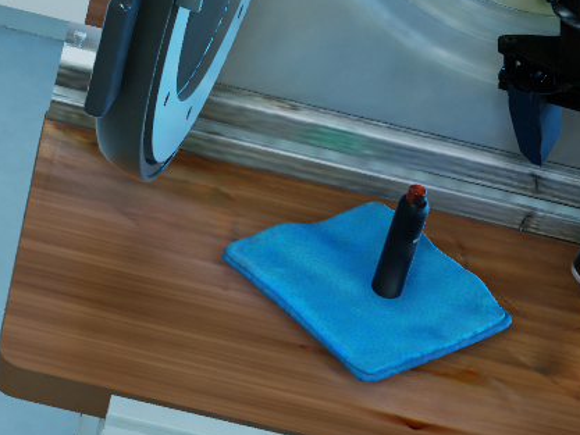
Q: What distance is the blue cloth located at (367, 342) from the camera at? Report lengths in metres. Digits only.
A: 1.75
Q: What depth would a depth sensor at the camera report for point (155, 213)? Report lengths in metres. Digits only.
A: 1.80
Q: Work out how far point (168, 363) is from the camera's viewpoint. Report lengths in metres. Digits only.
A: 1.71
